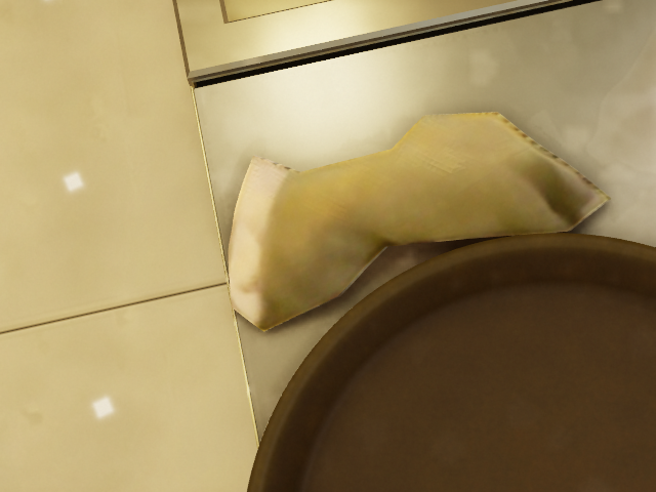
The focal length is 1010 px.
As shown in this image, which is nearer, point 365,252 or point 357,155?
point 365,252

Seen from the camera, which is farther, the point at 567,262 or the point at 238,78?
the point at 238,78

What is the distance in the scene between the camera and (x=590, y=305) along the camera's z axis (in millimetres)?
587

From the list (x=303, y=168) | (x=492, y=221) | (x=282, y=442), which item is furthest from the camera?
(x=303, y=168)

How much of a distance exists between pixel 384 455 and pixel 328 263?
0.370ft

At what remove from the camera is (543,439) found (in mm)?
561

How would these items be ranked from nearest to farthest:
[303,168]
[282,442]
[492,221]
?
1. [282,442]
2. [492,221]
3. [303,168]

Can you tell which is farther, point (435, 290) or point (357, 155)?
point (357, 155)

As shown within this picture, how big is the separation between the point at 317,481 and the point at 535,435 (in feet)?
0.406

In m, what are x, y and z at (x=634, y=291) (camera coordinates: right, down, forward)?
(0.177, 0.026, 0.585)

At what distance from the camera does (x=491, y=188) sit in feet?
1.945

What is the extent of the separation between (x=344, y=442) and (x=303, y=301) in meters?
0.084

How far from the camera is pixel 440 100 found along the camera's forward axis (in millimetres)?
646

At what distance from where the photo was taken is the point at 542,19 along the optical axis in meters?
0.663

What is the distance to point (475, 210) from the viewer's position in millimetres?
588

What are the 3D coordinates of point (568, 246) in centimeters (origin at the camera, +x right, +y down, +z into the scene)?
(13.7, 0.0, 57.9)

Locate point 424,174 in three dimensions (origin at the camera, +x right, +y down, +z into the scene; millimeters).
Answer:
(56, -41, 584)

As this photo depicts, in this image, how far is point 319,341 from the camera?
568 millimetres

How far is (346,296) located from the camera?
603 millimetres

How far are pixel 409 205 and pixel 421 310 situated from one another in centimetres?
6.1

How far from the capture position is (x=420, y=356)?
58.3 centimetres

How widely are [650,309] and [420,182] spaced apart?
0.151 meters

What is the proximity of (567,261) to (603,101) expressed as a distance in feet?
0.393
